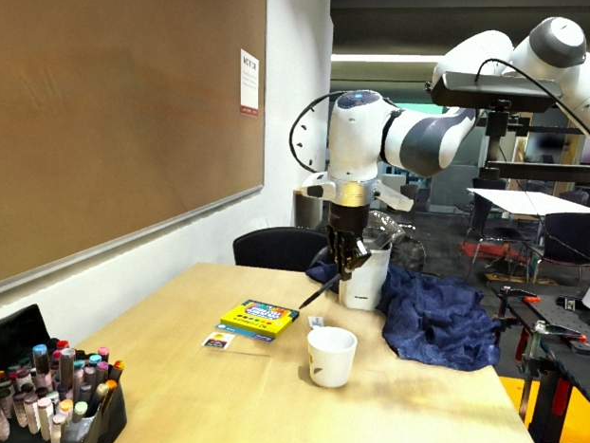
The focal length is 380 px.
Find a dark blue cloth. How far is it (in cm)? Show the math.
Position in the image: (427, 313)
Edge pixels: (374, 307), (493, 332)
Size in pixels = √((493 − 374)² + (332 − 307)²) = 122 px
Physical size ≈ 30.3 cm
Depth = focal length × physical size ÷ size in pixels = 380 × 30.3 ÷ 122 = 94.4 cm
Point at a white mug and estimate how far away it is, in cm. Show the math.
Position in the image: (336, 368)
Edge pixels: (329, 387), (332, 327)
Size in pixels = √((332 − 329)² + (387 − 327)²) = 60 px
Physical size ≈ 11.9 cm
Depth = focal length × physical size ÷ size in pixels = 380 × 11.9 ÷ 60 = 75.4 cm
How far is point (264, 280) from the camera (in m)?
1.293
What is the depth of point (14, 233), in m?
0.710
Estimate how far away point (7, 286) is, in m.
0.695
